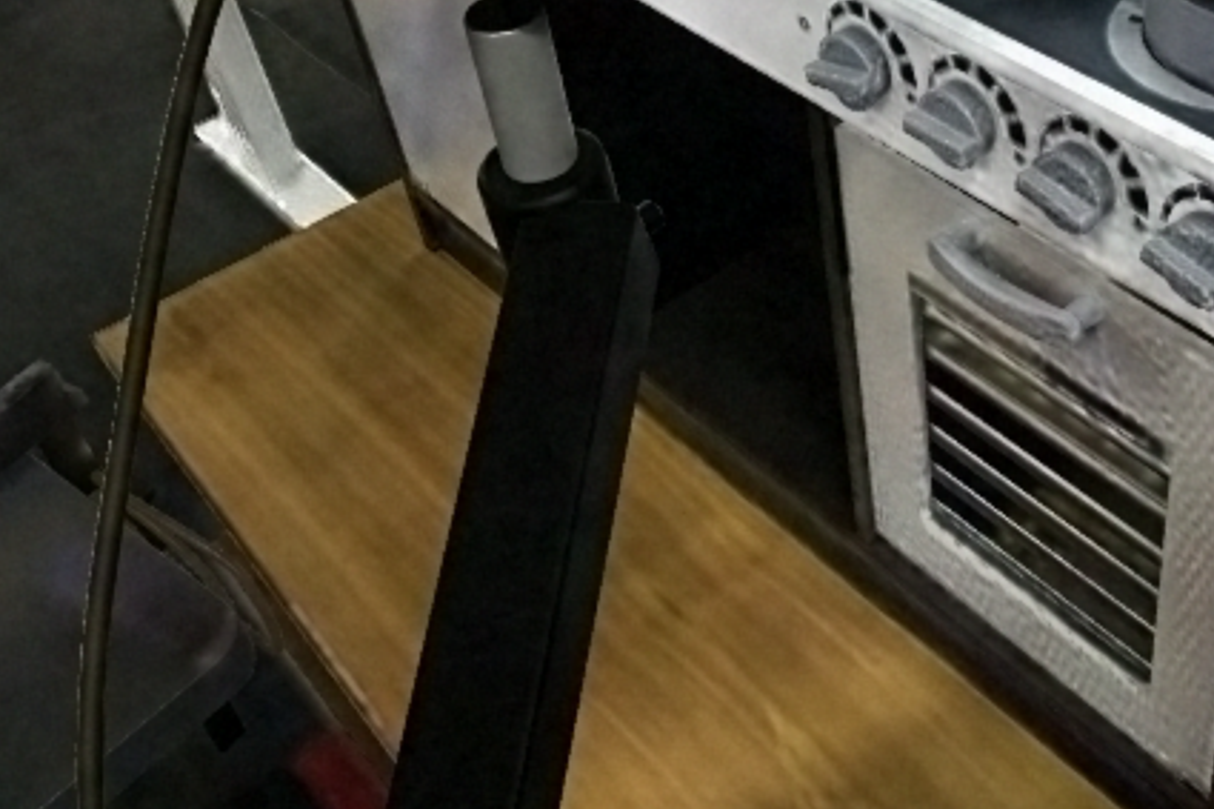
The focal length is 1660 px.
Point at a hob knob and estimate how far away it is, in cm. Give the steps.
Location: (1055, 178)
Opposite edges: (1036, 154), (1102, 220)
Span in the image = √((1102 - 1036)² + (220 - 154)²) = 93 px
Real span ≈ 4.1 cm
Distance = focal length × real span / span in the image = 1660 × 4.1 / 93 = 73.2 cm
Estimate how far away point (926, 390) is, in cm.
95.6
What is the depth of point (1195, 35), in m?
0.633
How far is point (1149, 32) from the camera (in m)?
0.664
